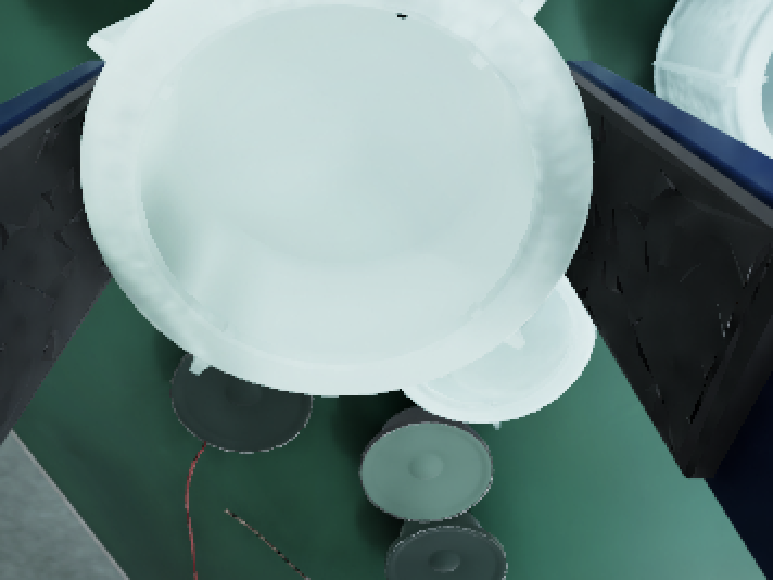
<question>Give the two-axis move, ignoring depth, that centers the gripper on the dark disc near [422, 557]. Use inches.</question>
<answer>1.2 right, 8.2 down</answer>
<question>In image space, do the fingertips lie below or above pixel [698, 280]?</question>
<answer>above</answer>
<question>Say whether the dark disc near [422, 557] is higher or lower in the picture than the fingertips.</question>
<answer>lower</answer>
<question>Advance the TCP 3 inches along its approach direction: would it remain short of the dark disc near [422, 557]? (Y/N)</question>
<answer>N</answer>
